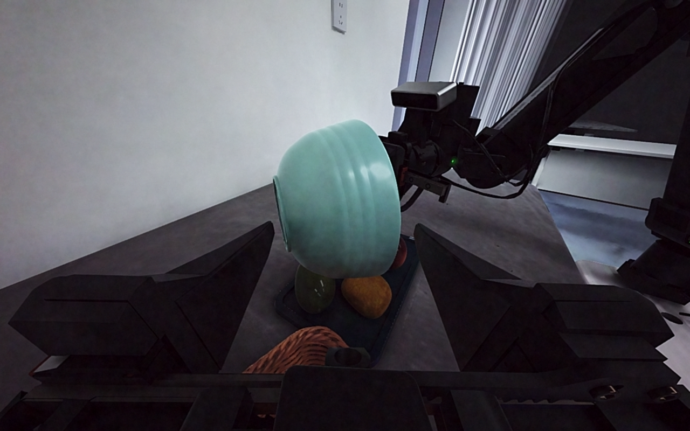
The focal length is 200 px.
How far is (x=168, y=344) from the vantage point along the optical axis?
0.064m

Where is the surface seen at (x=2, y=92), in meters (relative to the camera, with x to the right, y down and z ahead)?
(-0.445, -0.160, 0.263)

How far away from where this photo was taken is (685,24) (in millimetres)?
181

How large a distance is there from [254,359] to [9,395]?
0.765 ft

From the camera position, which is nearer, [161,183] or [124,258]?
[124,258]

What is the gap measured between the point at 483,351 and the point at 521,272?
395mm

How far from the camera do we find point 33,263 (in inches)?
12.73

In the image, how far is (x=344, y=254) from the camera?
113 millimetres

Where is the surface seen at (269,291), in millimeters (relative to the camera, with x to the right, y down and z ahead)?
(-117, 119, 315)

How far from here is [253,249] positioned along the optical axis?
105 mm

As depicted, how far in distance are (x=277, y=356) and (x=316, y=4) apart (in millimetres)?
896

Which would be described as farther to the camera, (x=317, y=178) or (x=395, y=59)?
(x=395, y=59)

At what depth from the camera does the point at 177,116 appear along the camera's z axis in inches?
16.53

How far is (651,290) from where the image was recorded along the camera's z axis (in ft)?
1.063

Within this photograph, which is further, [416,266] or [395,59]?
[395,59]

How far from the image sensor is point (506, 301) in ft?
0.219

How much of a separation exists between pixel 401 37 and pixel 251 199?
1.290m
